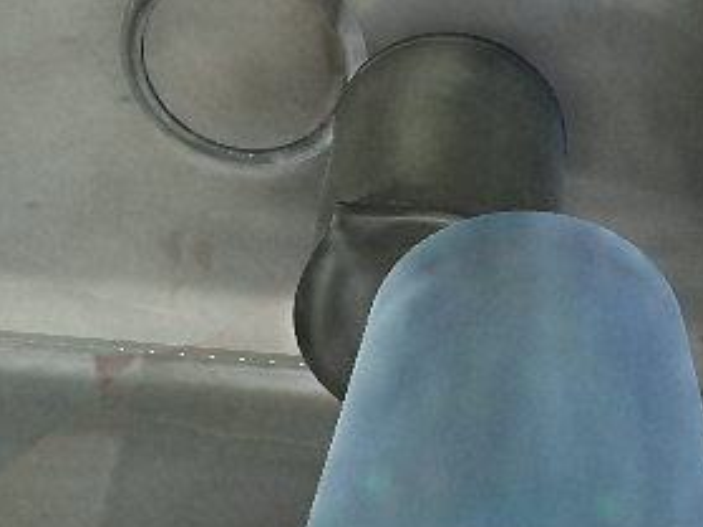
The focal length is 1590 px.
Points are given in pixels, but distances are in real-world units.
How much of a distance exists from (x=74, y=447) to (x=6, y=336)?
33mm

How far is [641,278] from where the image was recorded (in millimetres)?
177

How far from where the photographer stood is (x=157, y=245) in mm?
321

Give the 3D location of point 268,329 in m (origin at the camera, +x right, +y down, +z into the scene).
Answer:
(-0.017, 0.013, 0.330)

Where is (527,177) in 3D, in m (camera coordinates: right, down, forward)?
(0.029, -0.014, 0.258)

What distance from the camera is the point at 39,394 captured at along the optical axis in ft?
1.08

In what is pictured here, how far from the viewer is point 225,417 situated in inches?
12.76

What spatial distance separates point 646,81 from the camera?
28.9 cm

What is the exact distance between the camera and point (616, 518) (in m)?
0.14

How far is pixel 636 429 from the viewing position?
5.90 inches

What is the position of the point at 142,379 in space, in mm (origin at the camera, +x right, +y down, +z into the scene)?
(-42, 24, 331)

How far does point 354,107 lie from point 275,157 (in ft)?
0.09

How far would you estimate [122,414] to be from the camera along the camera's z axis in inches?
12.77

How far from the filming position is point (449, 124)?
261mm
